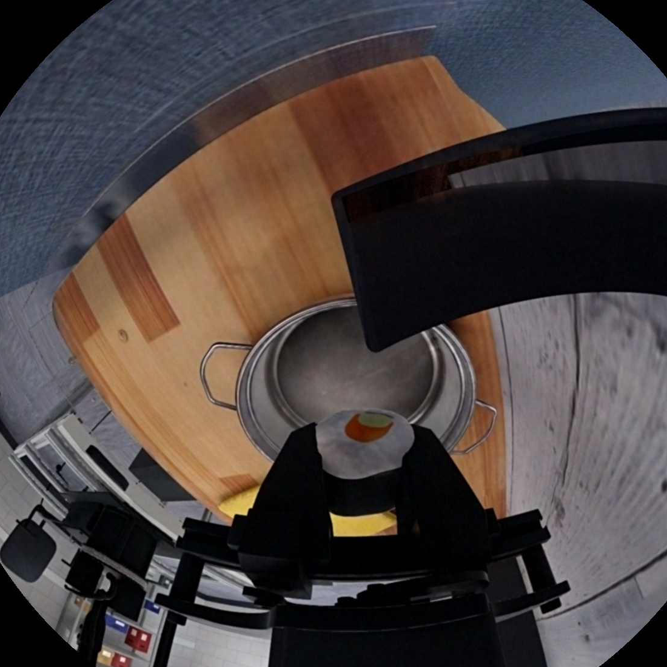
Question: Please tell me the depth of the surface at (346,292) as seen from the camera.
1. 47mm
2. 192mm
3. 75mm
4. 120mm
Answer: 4. 120mm

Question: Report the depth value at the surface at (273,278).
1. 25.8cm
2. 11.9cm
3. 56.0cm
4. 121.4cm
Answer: 2. 11.9cm

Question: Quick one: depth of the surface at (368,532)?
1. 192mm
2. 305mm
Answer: 1. 192mm

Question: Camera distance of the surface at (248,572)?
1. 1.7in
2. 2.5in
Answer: 1. 1.7in

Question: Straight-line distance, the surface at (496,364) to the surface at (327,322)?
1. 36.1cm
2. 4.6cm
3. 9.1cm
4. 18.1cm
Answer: 3. 9.1cm

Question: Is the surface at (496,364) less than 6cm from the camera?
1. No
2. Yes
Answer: 1. No

